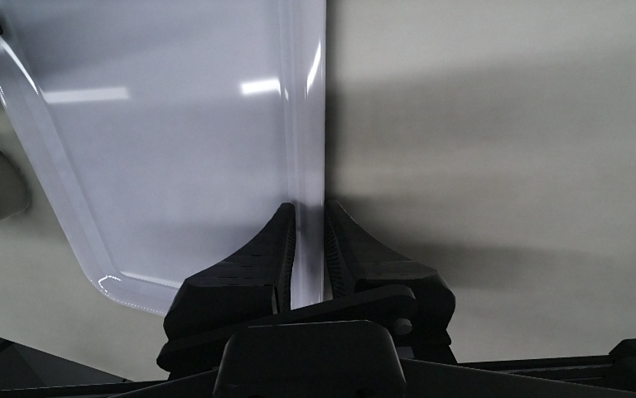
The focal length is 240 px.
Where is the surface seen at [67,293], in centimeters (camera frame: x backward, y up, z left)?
(-24.5, -9.5, 25.1)

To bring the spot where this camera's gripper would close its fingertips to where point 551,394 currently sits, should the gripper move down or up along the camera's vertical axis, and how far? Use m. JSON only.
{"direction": "down", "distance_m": 0.023}

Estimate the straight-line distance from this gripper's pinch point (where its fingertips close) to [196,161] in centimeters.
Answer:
6.8

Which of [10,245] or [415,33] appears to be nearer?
[415,33]

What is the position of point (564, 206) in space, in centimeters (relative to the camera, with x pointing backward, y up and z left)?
(-9.8, -0.3, -9.8)

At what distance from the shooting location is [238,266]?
0.066 metres

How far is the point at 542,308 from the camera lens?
4.62 inches

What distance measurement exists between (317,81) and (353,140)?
0.030m

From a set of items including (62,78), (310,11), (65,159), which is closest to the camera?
(310,11)

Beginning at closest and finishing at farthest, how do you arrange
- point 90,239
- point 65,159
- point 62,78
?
point 62,78, point 65,159, point 90,239

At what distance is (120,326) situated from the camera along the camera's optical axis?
24.2cm

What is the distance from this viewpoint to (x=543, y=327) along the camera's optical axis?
0.121 meters

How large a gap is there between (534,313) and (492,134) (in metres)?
0.093

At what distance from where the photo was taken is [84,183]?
164 mm

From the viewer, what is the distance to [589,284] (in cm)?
10.7

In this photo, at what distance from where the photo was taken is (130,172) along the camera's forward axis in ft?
0.489

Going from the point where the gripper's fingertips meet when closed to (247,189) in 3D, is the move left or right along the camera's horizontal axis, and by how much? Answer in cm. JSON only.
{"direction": "left", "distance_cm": 3.3}

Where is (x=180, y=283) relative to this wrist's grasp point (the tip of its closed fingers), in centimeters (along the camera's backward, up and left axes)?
(-5.5, -5.2, 9.6)

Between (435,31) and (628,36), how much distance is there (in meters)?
0.055

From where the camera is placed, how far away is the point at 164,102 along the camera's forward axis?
12.3 cm

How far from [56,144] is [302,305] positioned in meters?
0.185

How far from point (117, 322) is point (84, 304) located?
0.040 m

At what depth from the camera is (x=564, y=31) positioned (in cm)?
7.8

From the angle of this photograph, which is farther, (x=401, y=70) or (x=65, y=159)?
(x=65, y=159)

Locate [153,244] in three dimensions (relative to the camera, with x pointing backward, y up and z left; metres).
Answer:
(-0.169, -0.031, 0.114)

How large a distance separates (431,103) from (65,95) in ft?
0.636

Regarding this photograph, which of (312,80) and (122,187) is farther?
(122,187)
